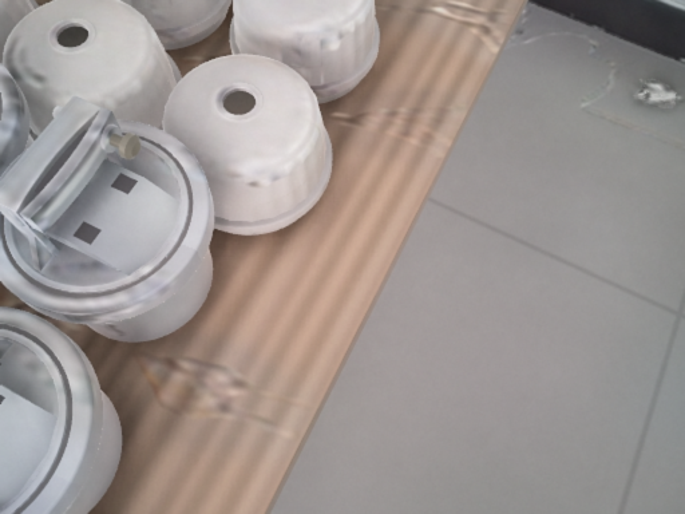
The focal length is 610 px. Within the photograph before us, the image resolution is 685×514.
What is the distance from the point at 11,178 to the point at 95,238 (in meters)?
0.020

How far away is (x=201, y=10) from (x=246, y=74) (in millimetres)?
51

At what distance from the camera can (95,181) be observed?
0.135m

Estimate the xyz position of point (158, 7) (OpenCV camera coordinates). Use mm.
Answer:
(-57, -77, 189)

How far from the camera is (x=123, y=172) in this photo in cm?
13.6

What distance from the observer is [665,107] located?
2.879ft

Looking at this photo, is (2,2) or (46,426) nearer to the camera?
(46,426)

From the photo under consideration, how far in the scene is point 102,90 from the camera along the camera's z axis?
0.161 meters

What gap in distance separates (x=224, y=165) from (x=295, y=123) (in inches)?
0.85

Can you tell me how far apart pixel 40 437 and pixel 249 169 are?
0.075 metres

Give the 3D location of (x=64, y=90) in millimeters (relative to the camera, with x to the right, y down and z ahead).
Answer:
(-73, -44, 160)

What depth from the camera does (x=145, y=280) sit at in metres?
0.130

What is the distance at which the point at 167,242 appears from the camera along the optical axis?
0.134 meters

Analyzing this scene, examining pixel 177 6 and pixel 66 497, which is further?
pixel 177 6

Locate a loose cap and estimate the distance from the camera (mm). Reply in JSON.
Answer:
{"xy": [270, 158], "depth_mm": 154}

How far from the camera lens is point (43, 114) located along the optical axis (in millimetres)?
163

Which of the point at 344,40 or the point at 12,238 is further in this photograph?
the point at 344,40

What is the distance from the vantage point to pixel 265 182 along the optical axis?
0.155 metres
